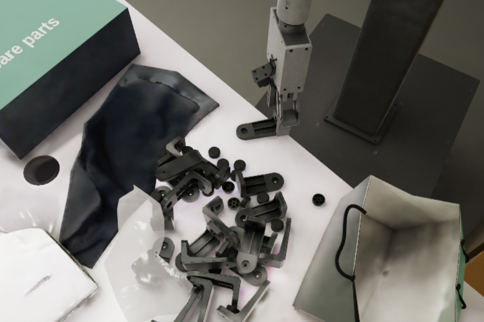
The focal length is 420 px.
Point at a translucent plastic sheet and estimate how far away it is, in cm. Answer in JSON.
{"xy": [133, 278], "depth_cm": 62.8}
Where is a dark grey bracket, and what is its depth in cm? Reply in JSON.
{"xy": [209, 214], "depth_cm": 69.4}
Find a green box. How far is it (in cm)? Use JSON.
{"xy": [48, 113], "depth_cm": 75.9}
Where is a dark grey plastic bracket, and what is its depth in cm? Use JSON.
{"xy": [252, 133], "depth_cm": 81.3}
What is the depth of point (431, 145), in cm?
124.9
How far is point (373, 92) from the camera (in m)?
1.102
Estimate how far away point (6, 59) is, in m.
0.712
